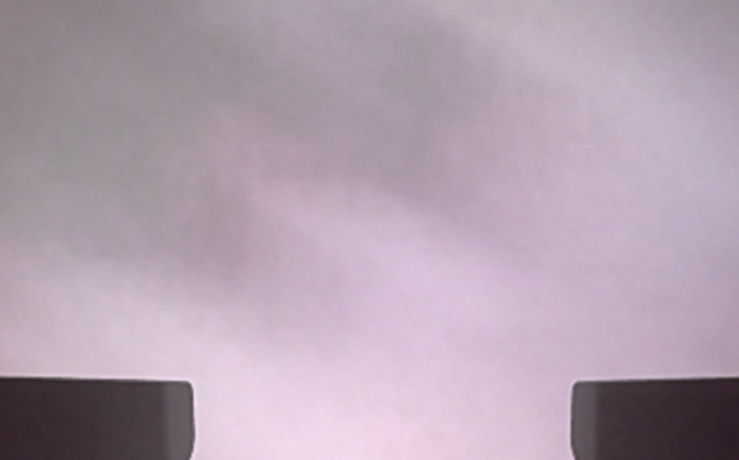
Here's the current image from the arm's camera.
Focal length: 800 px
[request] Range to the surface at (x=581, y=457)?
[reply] Maybe 115 millimetres.
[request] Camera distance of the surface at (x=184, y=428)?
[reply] About 118 millimetres from the camera.
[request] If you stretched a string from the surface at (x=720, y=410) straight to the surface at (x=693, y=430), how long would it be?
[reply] The distance is about 6 millimetres.
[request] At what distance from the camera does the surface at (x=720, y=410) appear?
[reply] 76 millimetres, roughly.
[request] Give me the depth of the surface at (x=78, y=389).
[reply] It's roughly 85 millimetres from the lens.
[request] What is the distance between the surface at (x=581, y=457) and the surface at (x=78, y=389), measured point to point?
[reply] I get 70 millimetres.
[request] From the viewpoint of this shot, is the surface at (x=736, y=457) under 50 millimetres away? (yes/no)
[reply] no
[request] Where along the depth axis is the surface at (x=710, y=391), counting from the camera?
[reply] About 77 millimetres from the camera.
